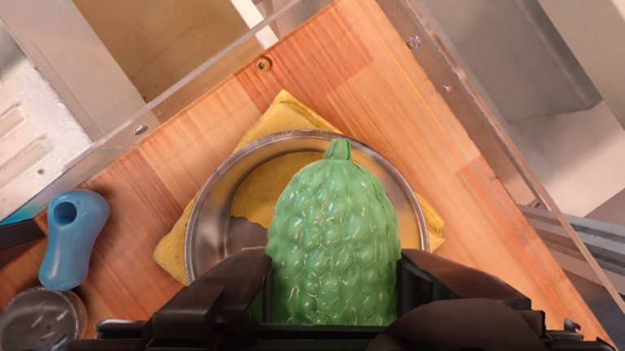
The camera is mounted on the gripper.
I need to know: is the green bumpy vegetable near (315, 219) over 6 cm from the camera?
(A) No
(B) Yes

B

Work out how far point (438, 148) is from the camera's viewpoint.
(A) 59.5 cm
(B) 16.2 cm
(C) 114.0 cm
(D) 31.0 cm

B

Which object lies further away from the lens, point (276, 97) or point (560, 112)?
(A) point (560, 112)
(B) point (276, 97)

A

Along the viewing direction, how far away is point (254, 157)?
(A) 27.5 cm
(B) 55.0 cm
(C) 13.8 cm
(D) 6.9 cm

C

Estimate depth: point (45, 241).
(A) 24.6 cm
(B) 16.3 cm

B

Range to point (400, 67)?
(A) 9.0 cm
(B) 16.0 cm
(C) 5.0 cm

B

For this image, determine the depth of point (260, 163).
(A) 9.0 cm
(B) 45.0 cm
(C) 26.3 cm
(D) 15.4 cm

D

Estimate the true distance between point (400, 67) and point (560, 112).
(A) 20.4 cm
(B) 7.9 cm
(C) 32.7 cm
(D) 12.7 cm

C

